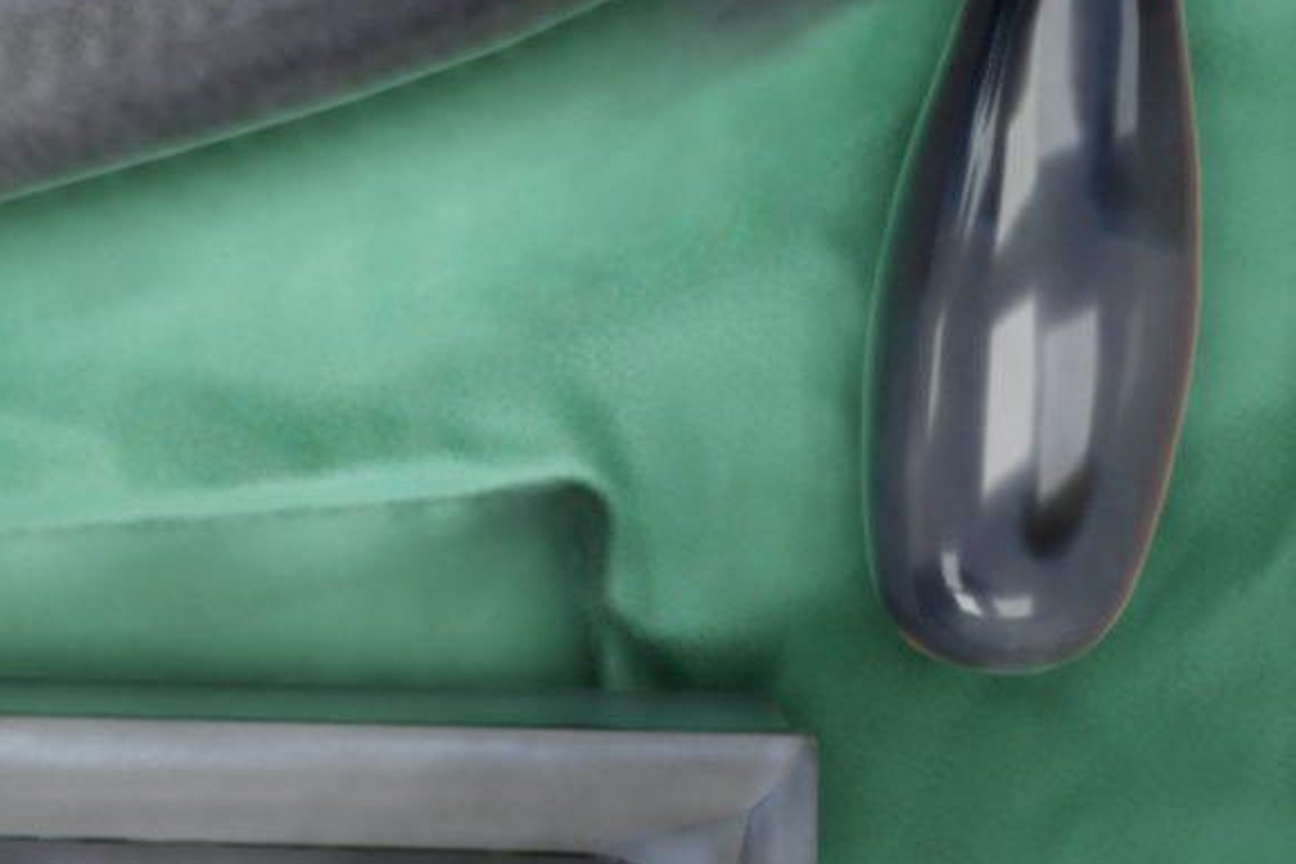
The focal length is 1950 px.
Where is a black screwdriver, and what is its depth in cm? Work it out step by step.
Pixel: (1030, 98)
Endpoints: (910, 144), (1198, 170)
Apparent size = sqrt((1198 - 910)**2 + (170 - 144)**2) = 289 px
True size ~ 2.9 cm
Depth = focal length * true size / apparent size = 1950 * 2.9 / 289 = 19.6 cm
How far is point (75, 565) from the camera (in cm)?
24.4
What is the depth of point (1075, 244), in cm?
19.4
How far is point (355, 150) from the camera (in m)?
0.234
